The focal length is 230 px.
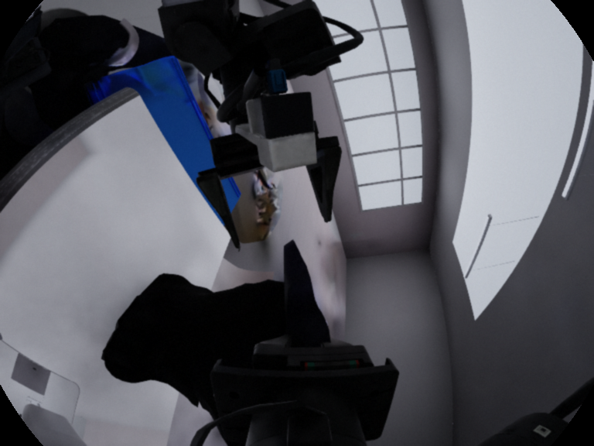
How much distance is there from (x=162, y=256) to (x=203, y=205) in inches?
8.05

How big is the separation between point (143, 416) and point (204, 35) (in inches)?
23.98

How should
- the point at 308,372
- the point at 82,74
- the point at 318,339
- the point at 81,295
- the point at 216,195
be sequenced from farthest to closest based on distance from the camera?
the point at 82,74 > the point at 81,295 > the point at 216,195 > the point at 318,339 > the point at 308,372

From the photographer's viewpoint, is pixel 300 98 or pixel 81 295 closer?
pixel 300 98

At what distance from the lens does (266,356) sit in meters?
0.117

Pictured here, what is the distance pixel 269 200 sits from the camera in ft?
5.341

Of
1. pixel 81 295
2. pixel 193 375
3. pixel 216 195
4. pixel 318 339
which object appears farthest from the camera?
pixel 81 295

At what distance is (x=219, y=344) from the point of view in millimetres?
261

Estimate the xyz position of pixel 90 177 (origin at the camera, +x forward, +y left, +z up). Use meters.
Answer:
(0.295, 0.370, 0.081)

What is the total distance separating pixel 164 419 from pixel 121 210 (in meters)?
0.459

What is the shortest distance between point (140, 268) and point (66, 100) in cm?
46.1

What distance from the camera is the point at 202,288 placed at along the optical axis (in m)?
0.437

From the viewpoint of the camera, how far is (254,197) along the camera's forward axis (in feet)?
5.011

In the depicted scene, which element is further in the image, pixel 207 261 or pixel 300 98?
pixel 207 261

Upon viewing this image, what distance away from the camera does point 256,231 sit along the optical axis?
5.763 feet

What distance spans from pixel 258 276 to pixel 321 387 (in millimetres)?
960

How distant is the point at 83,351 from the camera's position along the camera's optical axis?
224 mm

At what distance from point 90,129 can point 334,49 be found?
44.5 cm

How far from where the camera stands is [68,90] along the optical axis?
299mm

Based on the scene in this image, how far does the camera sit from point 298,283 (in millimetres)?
209

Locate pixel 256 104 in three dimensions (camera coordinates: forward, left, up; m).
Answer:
(0.126, 0.024, 0.071)

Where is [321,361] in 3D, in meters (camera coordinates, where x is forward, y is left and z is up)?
(0.110, -0.013, -0.075)
